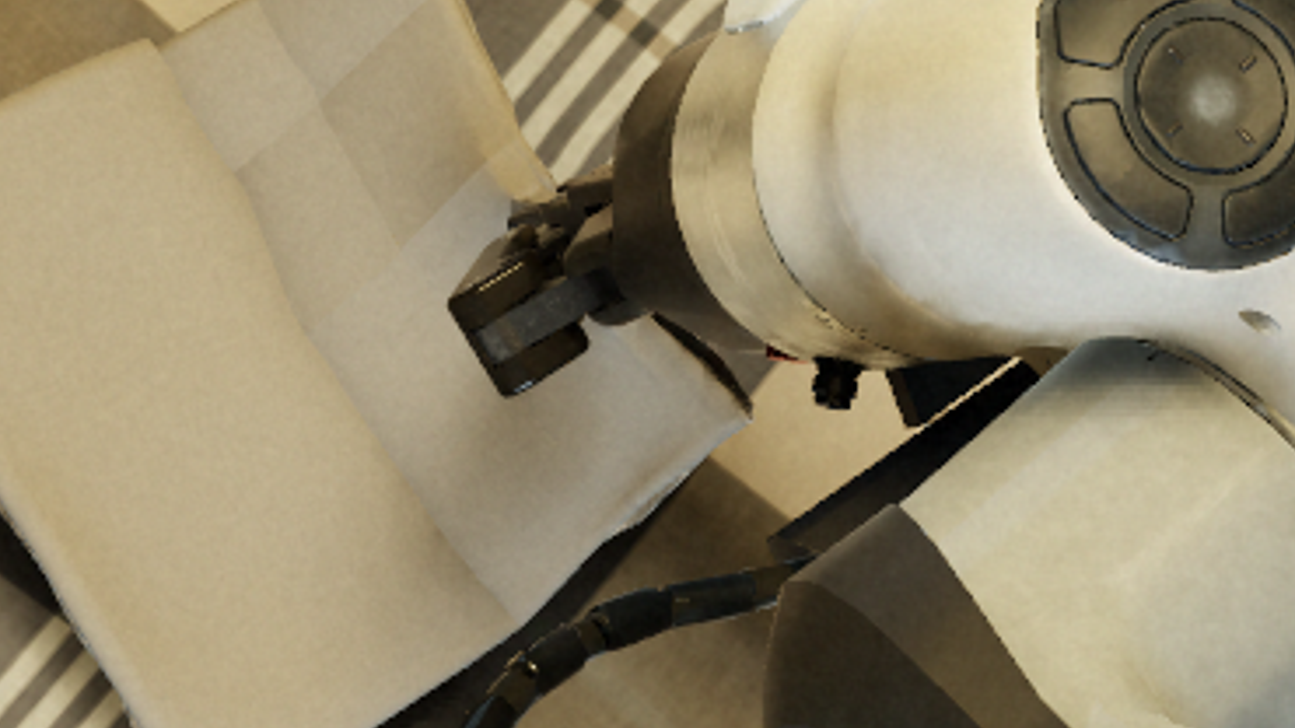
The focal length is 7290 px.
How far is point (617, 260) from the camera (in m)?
1.637
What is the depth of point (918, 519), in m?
1.482
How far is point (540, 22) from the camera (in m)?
1.893
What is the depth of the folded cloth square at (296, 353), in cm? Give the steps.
Physical span: about 17.8 cm
Edge pixels: (99, 56), (492, 647)
Span in the image = sqrt((492 - 99)^2 + (647 - 56)^2) = 710 px
Distance = focal length * physical span / span in the image = 7290 * 17.8 / 710 = 182.8 cm
